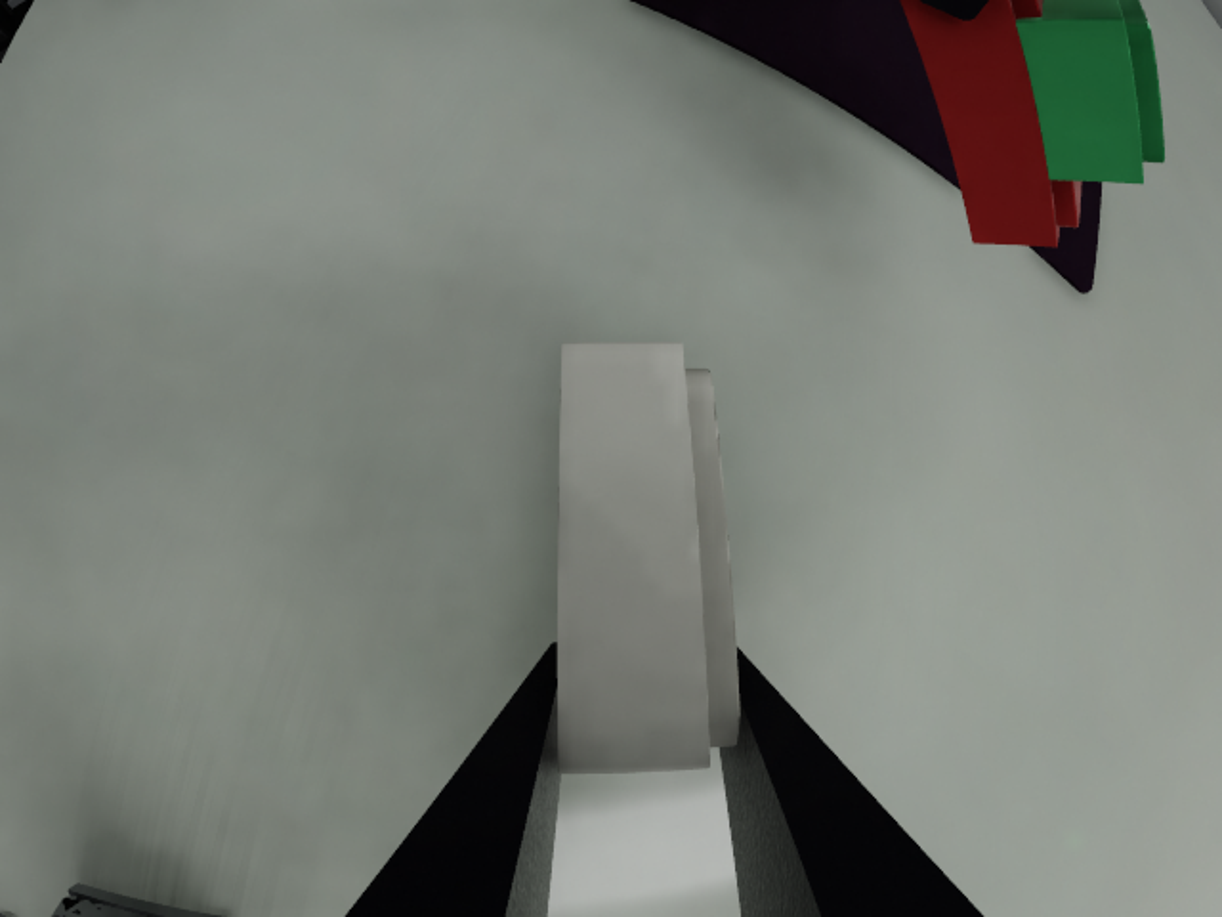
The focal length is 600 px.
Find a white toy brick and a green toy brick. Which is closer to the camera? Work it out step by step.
White toy brick: at (634, 530), depth ≈ 8.2 cm
Green toy brick: at (1114, 90), depth ≈ 6.1 cm
Comparison: 6.1 < 8.2
Closer to the camera: green toy brick
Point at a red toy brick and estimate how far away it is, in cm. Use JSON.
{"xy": [963, 75], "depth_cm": 7.8}
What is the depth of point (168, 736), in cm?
14.1
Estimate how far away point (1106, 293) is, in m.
0.194
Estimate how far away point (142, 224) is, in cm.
16.3
